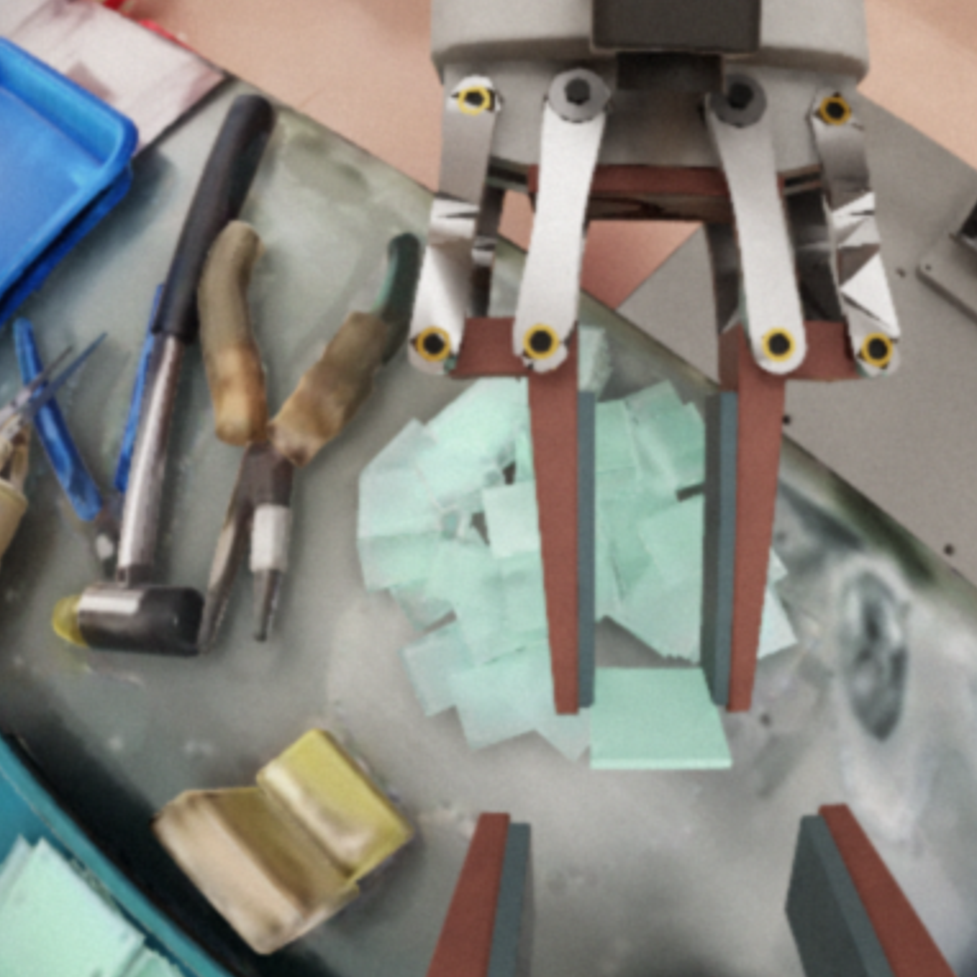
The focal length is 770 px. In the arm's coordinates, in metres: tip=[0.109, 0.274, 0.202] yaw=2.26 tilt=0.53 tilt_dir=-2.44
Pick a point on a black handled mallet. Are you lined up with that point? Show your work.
Black handled mallet: pixel (234, 157)
Spot straight below the gripper: (623, 802)
Gap right in the picture ≈ -0.164 m
Gap up in the picture ≈ 0.248 m
Picture right, in the arm's axes = (cos(yaw), sin(yaw)) = (cos(2.26), sin(2.26)) = (-0.636, 0.772)
Picture up, in the arm's axes = (-sin(yaw), cos(yaw)) = (-0.772, -0.636)
Move = gap right * picture right + gap up * picture up = -0.164 * (-0.636, 0.772) + 0.248 * (-0.772, -0.636) = (-0.087, -0.284) m
New position = tip + move = (0.109, 0.274) + (-0.087, -0.284) = (0.022, -0.010) m
Length of the move = sqrt((-0.087)^2 + (-0.284)^2) = 0.297 m
Lined up (within 0.02 m)? 0.297 >= 0.02, so no
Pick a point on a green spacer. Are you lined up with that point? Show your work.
Green spacer: pixel (637, 721)
Spot straight below the gripper: (623, 802)
Gap right in the picture ≈ -0.003 m
Gap up in the picture ≈ 0.023 m
Picture right, in the arm's axes = (cos(yaw), sin(yaw)) = (cos(2.26), sin(2.26)) = (-0.636, 0.772)
Picture up, in the arm's axes = (-sin(yaw), cos(yaw)) = (-0.772, -0.636)
Move = gap right * picture right + gap up * picture up = -0.003 * (-0.636, 0.772) + 0.023 * (-0.772, -0.636) = (-0.016, -0.017) m
New position = tip + move = (0.109, 0.274) + (-0.016, -0.017) = (0.093, 0.257) m
Length of the move = sqrt((-0.016)^2 + (-0.017)^2) = 0.023 m
Lined up (within 0.02 m)? 0.023 >= 0.02, so no
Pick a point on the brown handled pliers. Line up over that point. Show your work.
Brown handled pliers: pixel (360, 334)
Spot straight below the gripper: (623, 802)
Gap right in the picture ≈ -0.090 m
Gap up in the picture ≈ 0.152 m
Picture right, in the arm's axes = (cos(yaw), sin(yaw)) = (cos(2.26), sin(2.26)) = (-0.636, 0.772)
Picture up, in the arm's axes = (-sin(yaw), cos(yaw)) = (-0.772, -0.636)
Move = gap right * picture right + gap up * picture up = -0.090 * (-0.636, 0.772) + 0.152 * (-0.772, -0.636) = (-0.060, -0.166) m
New position = tip + move = (0.109, 0.274) + (-0.060, -0.166) = (0.049, 0.108) m
Length of the move = sqrt((-0.060)^2 + (-0.166)^2) = 0.177 m
Lined up to begin with (within 0.02 m)? 0.177 >= 0.02, so no
